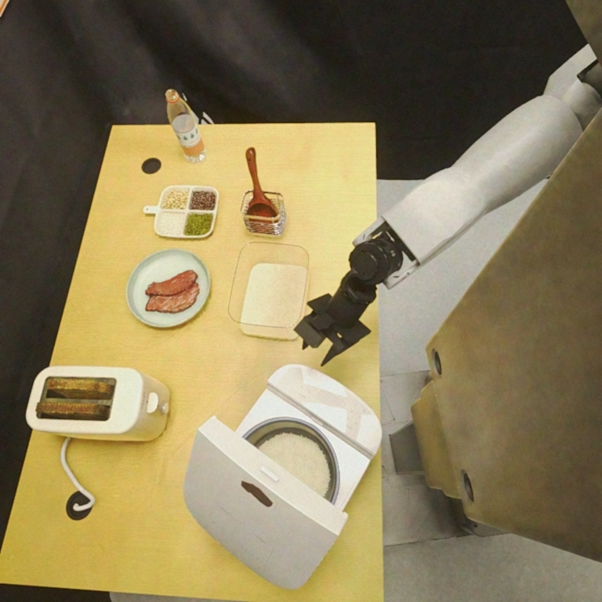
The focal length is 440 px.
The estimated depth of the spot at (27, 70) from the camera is 104cm.
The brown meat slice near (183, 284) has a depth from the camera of 108cm.
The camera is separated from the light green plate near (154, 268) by 112cm.
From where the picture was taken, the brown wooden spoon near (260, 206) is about 111cm away.
